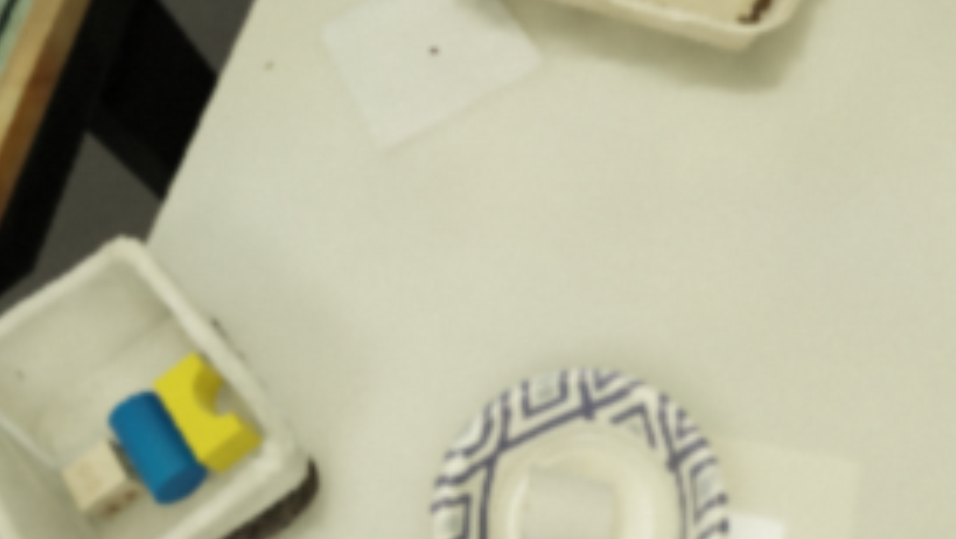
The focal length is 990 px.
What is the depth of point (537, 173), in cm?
63.8
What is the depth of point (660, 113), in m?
0.64
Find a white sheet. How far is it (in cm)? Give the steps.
Location: (393, 85)
Opposite edges: (347, 90), (504, 4)
Apparent size = √((504 − 347)² + (90 − 4)²) = 179 px
Physical size ≈ 12.6 cm
Distance = focal length × physical size / apparent size = 990 × 12.6 / 179 = 69.7 cm
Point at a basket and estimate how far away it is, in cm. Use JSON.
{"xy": [64, 383], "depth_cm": 59.6}
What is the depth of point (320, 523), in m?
0.56
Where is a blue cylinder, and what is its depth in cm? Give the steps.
Location: (159, 446)
Opposite edges: (125, 399), (188, 496)
Apparent size = √((188 − 125)² + (496 − 399)²) = 116 px
Physical size ≈ 6.7 cm
Distance = focal length × physical size / apparent size = 990 × 6.7 / 116 = 57.2 cm
